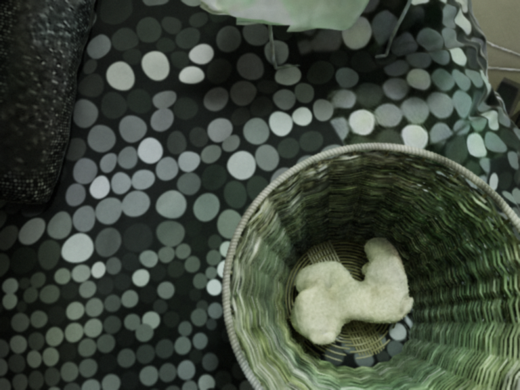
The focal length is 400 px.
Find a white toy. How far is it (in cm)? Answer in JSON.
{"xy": [379, 304], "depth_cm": 51.1}
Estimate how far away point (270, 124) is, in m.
0.671
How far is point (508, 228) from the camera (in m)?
0.358
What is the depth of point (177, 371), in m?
0.594
